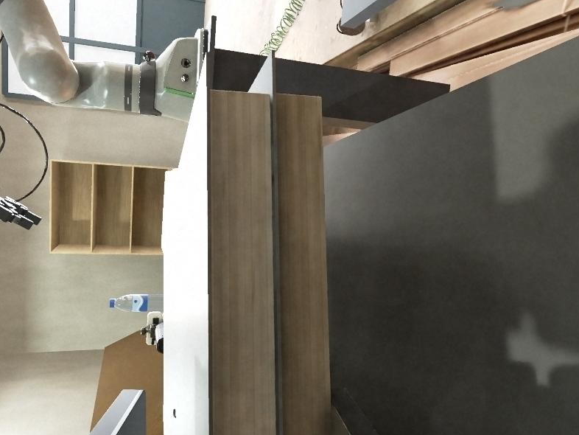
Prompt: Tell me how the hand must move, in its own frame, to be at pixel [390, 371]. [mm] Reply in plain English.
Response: In the gripper frame, the offset from the fingertips to pixel [390, 371] is 52 millimetres to the right, 13 millimetres up and 7 millimetres forward.

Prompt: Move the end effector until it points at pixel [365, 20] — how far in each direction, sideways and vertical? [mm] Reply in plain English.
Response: 97 millimetres to the right and 220 millimetres up to line up with pixel [365, 20].

